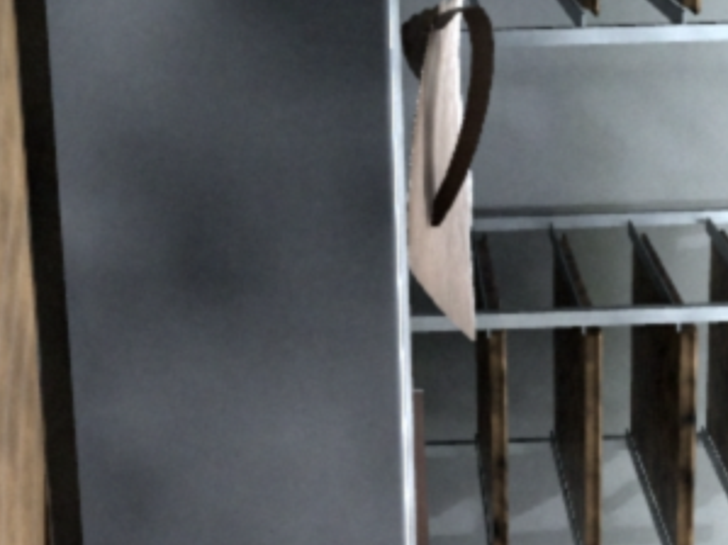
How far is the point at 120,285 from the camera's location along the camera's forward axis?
8.41 inches

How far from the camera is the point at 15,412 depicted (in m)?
1.049

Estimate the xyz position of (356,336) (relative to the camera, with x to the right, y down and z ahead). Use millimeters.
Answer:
(-1, 8, 214)

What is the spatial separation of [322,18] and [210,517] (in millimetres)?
65

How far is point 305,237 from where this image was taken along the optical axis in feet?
0.697

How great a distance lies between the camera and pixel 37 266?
0.284 m

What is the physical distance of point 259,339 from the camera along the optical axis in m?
0.214

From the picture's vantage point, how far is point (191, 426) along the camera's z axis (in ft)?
0.708

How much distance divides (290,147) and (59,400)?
94 mm

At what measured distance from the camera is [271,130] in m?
0.211

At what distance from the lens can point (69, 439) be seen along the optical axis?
287 mm

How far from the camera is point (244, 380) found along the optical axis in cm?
21.5

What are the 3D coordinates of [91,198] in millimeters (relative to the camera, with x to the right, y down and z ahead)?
(-34, -9, 212)

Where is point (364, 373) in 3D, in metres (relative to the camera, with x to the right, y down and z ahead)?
(0.000, 0.013, 0.215)

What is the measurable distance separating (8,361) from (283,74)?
2.785 feet

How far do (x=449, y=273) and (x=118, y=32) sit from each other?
58.4cm
